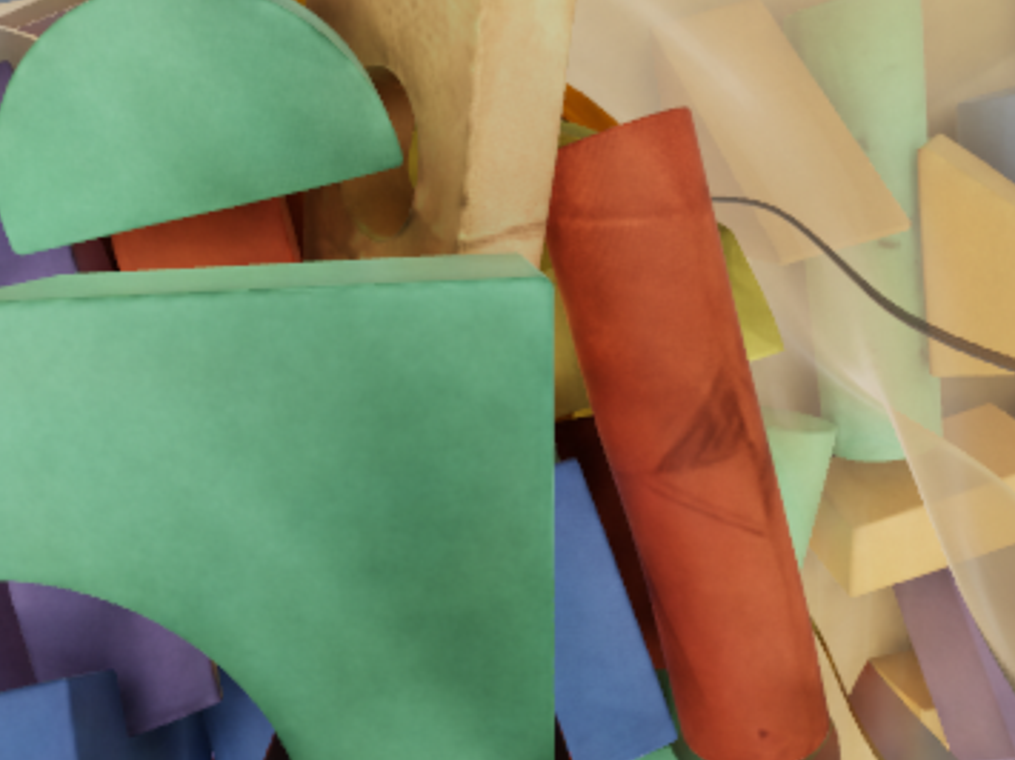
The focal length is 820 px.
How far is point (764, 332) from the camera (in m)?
0.218
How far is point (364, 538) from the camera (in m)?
0.102
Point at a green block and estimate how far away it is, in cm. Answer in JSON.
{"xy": [121, 81], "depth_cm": 14.8}
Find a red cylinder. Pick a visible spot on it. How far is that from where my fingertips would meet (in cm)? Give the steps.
Where the fingertips would meet: at (418, 747), depth ≈ 13.9 cm
Red cylinder: at (716, 612), depth ≈ 18.6 cm
Forward = object depth - fingertip depth = 18.6 - 13.9 = 4.7 cm
Right of the fingertips ≈ 6.8 cm
Down from the fingertips ≈ -1.4 cm
Distance = sqrt(forward^2 + right^2 + down^2) = sqrt(4.7^2 + 6.8^2 + (-1.4)^2) = 8.4 cm
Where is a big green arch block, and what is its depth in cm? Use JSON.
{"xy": [158, 427], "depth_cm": 9.8}
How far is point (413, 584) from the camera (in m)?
0.104
